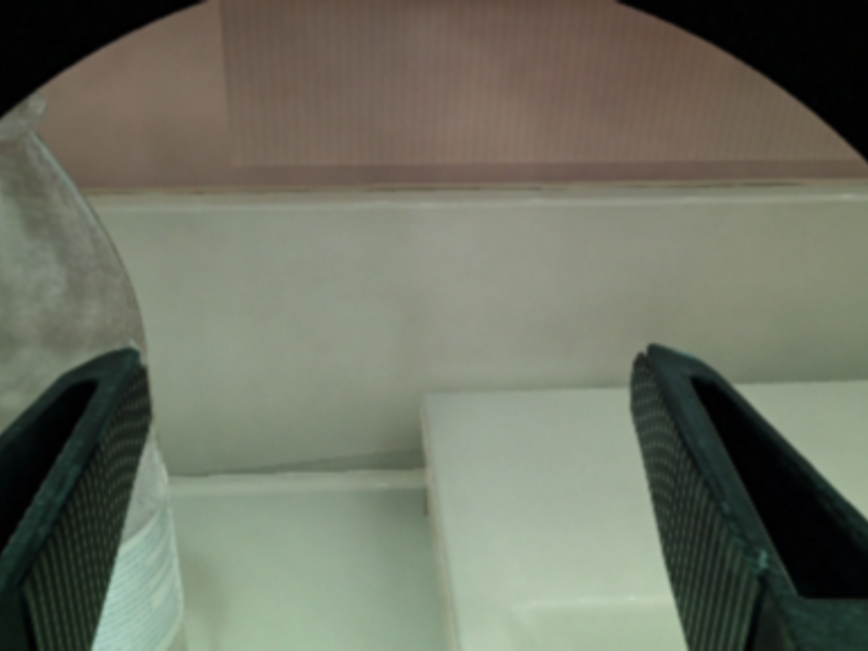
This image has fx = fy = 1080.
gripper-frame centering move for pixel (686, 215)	10.4 centimetres to the right and 7.8 centimetres down
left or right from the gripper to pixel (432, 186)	Right
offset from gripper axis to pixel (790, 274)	14.8 centimetres to the right and 10.5 centimetres down
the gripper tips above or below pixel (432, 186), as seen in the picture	Below
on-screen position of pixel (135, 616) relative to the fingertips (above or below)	Below
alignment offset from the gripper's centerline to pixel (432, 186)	1.1 centimetres to the right and 6.8 centimetres down
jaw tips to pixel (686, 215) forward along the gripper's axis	24.9 centimetres
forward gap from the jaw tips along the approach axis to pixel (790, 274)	25.6 centimetres
